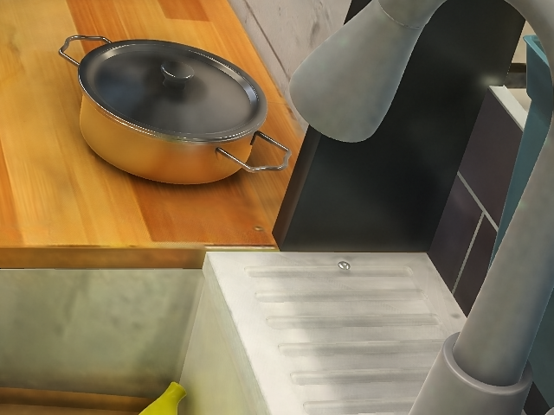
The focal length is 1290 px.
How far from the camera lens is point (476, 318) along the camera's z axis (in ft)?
1.458

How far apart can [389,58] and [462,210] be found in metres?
0.182

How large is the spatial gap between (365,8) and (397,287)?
0.663ft

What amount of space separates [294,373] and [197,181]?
13.4 centimetres

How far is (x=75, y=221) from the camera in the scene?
1.968ft

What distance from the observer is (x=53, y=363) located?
2.034 ft

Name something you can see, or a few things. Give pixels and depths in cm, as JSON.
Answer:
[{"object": "cooking pot lid", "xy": [192, 97], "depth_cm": 65.3}]

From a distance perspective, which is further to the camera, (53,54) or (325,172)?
(53,54)

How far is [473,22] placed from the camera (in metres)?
0.570

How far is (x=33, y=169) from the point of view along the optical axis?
2.060ft

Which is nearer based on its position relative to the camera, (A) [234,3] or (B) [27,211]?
(B) [27,211]

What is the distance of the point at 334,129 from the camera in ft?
1.527

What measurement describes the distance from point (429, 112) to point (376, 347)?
111mm

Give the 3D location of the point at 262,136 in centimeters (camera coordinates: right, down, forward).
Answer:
(-0.7, -3.6, 65.6)

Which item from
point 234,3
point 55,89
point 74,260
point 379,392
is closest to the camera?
point 379,392

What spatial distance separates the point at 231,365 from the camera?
1.901 feet

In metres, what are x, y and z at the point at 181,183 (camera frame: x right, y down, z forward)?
(-0.048, -0.012, 0.641)

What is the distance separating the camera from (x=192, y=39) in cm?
78.1
